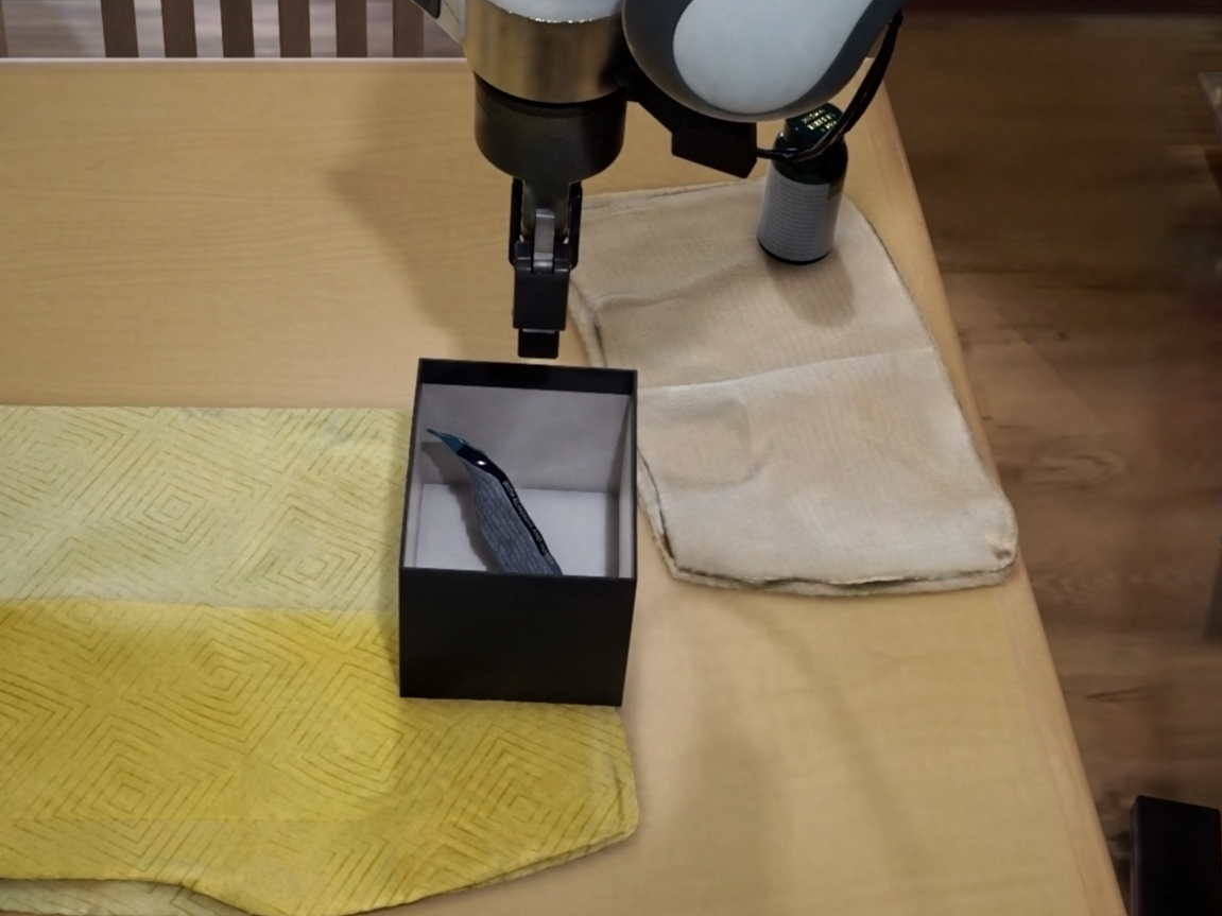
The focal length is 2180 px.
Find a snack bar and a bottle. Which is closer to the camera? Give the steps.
Snack bar: pixel (488, 487), depth ≈ 118.5 cm
Bottle: pixel (792, 200), depth ≈ 139.1 cm
Compare the depths: 118.5 < 139.1
Closer to the camera: snack bar
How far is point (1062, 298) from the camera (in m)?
2.603
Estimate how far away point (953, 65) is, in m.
2.901
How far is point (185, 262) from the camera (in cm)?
139.0
